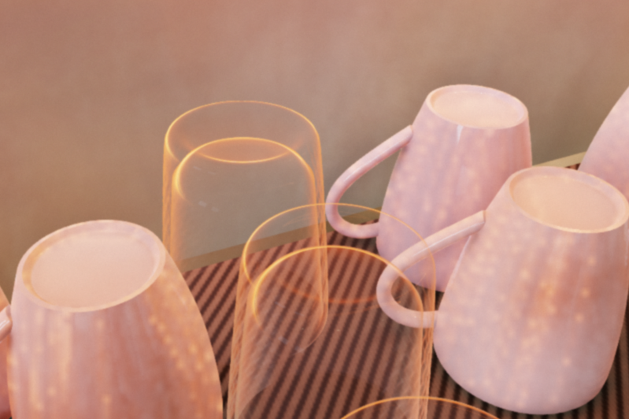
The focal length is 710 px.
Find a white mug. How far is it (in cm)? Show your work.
Pixel: (553, 318)
Edge pixels: (527, 167), (527, 413)
Size in the image = 413 - 167 = 246 px
Real size ≈ 10.1 cm
Depth = focal length × real size / size in the image = 710 × 10.1 / 246 = 29.2 cm
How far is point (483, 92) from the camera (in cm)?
34.9
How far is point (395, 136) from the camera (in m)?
0.343
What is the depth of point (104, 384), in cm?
22.5
